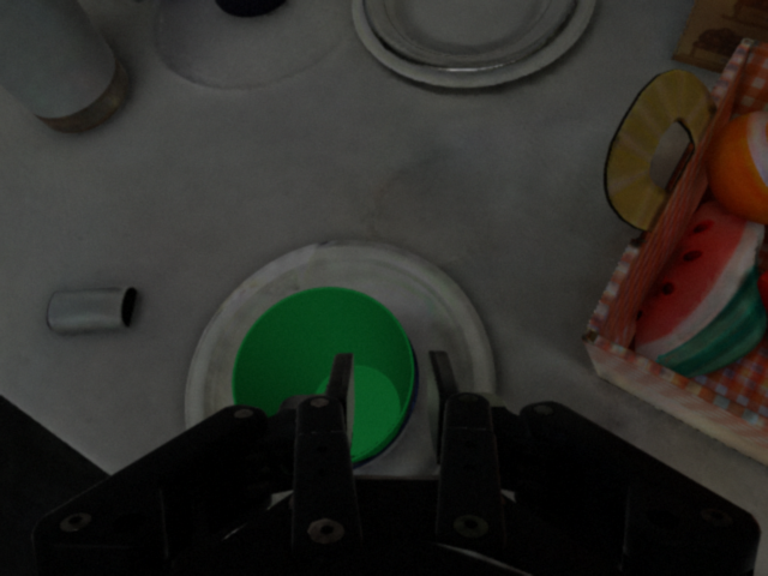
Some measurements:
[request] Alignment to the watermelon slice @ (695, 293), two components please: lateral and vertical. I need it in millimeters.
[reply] 147 millimetres right; 6 millimetres up
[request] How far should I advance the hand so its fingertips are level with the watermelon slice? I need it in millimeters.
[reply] 87 millimetres
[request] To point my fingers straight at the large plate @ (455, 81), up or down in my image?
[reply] up
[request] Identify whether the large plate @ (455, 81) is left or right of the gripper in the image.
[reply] right
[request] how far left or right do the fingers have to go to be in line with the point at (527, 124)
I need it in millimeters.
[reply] 95 millimetres right
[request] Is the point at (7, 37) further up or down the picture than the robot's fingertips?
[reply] up
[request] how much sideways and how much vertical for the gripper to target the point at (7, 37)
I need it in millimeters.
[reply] 238 millimetres left; 137 millimetres up
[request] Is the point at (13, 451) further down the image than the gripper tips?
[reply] yes
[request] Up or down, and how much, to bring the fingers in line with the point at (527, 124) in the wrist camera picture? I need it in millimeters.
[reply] 85 millimetres up
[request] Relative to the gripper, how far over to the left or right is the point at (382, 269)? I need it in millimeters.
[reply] 4 millimetres left
